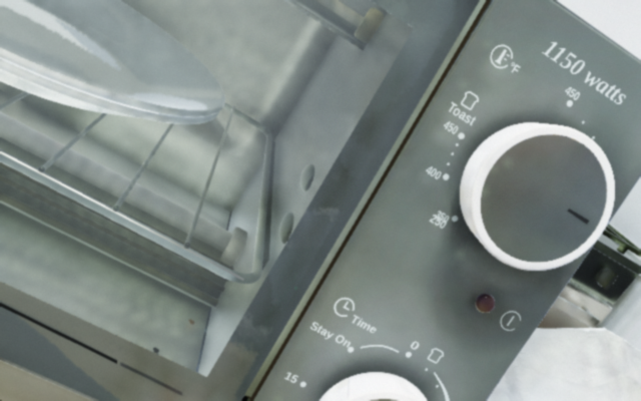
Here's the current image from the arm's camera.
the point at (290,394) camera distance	20.7 cm.
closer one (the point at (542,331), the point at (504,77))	The point at (504,77).
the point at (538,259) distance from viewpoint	18.6 cm.
